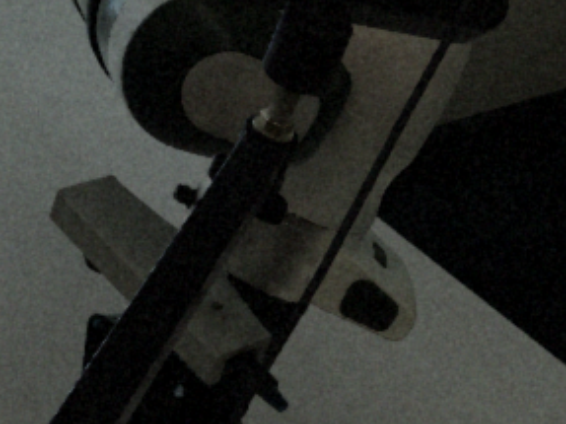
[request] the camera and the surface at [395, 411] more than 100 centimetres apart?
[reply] yes
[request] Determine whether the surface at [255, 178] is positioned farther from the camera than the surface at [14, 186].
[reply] no
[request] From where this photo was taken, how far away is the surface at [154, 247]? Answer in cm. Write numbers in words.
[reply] one hundred twenty-three centimetres
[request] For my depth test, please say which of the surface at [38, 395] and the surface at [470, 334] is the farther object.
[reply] the surface at [470, 334]
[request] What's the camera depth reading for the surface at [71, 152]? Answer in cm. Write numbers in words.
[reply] one hundred eighty-four centimetres
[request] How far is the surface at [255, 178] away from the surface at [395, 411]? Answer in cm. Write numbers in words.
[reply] seventy-one centimetres
